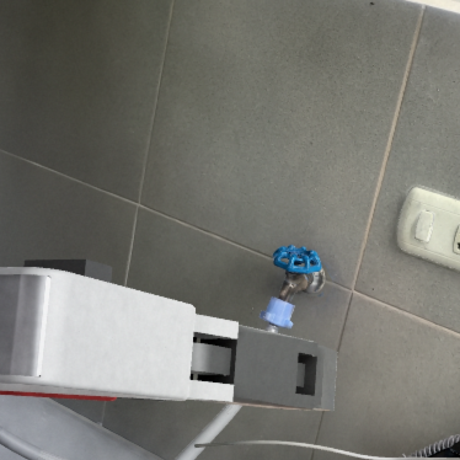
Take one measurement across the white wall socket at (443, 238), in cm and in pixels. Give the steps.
True size ≈ 7.8 cm
Endpoints: (436, 261), (457, 198)
Size in the image = √((457 − 436)² + (261 − 198)²) = 66 px
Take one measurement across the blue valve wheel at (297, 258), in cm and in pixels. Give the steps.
True size ≈ 5.9 cm
Endpoints: (273, 255), (320, 262)
Size in the image = √((320 − 273)² + (262 − 255)²) = 48 px
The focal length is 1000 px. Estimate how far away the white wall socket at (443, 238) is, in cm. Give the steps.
Distance = focal length × true size ÷ size in the image = 1000 × 7.8 ÷ 66 = 118.2 cm
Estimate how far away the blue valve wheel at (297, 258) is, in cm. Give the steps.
Distance = focal length × true size ÷ size in the image = 1000 × 5.9 ÷ 48 = 122.9 cm
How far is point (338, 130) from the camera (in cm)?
120.1
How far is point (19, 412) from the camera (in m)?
1.600
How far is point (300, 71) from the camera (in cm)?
121.4
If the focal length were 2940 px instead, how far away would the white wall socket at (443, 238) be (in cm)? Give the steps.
Distance = focal length × true size ÷ size in the image = 2940 × 7.8 ÷ 66 = 347.5 cm
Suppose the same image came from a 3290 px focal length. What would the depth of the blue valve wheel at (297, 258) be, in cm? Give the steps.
Distance = focal length × true size ÷ size in the image = 3290 × 5.9 ÷ 48 = 404.4 cm
